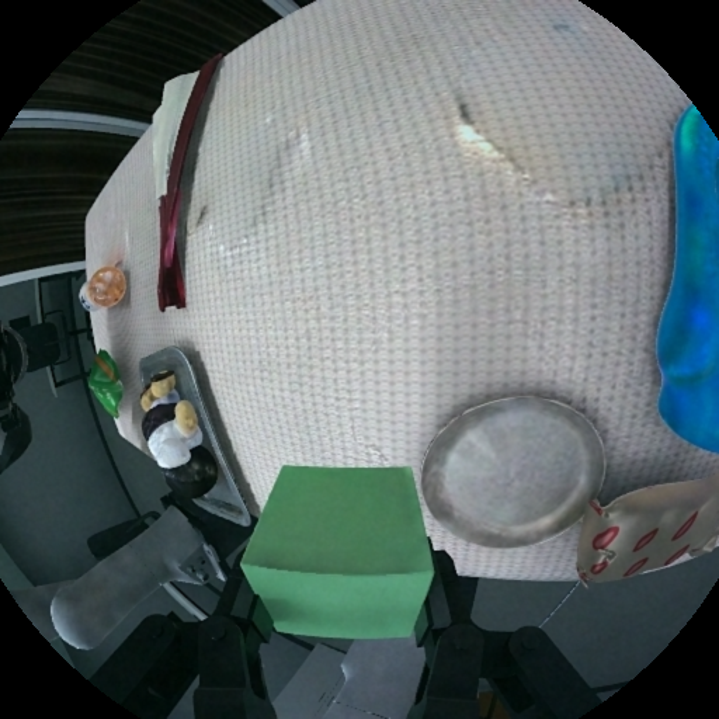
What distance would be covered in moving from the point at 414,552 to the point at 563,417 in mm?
150

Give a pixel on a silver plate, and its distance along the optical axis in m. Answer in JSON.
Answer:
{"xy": [521, 465], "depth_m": 0.175}

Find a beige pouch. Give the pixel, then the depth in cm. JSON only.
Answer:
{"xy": [614, 545], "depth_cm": 10.9}

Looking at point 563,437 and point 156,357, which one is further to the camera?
point 156,357

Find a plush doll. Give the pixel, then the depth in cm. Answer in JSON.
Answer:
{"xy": [160, 424], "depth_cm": 29.7}

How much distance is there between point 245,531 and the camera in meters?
0.560

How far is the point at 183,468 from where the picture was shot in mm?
289

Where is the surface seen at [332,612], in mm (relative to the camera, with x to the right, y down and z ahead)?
(-8, 76, 63)

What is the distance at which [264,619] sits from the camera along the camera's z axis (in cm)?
6.1

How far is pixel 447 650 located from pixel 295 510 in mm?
61

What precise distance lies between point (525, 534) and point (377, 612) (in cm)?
18.9

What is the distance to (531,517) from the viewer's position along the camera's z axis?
180 mm

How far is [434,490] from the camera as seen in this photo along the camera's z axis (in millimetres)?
206

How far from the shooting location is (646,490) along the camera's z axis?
0.114 meters

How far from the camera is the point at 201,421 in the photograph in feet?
1.082

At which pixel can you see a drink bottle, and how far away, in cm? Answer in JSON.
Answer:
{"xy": [94, 289], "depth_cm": 30.5}

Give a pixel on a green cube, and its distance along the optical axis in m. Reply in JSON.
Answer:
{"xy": [337, 556], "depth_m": 0.063}

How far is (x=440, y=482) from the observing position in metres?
0.206

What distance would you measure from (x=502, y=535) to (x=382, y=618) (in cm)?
18.1

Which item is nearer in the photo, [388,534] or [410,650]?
[388,534]

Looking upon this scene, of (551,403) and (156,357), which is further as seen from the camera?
(156,357)

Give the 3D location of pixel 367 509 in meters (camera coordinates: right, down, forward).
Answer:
(0.002, 0.046, 0.082)
